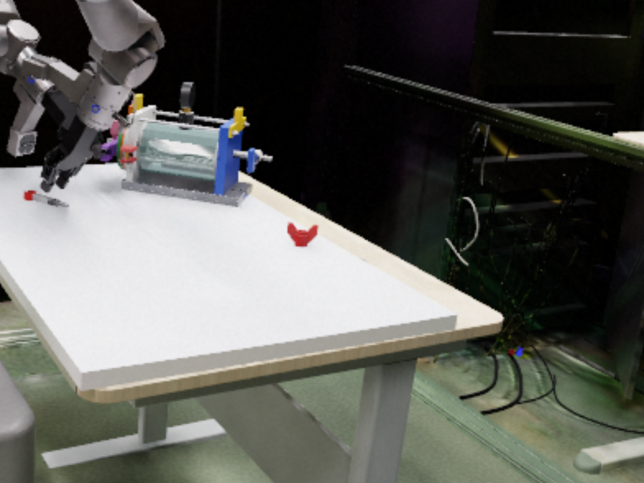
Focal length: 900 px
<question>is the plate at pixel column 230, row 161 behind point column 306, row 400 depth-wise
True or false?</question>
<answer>False.</answer>
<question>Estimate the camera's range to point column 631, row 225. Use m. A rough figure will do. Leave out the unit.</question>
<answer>2.6</answer>
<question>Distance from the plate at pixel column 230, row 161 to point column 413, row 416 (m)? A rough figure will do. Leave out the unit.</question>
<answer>1.0</answer>
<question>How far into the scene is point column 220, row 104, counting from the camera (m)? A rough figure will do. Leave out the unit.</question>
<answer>2.8</answer>
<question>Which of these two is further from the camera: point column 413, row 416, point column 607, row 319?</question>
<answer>point column 607, row 319</answer>
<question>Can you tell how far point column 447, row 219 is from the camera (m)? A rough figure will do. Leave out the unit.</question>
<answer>2.5</answer>
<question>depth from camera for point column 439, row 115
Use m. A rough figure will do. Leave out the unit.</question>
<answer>2.4</answer>
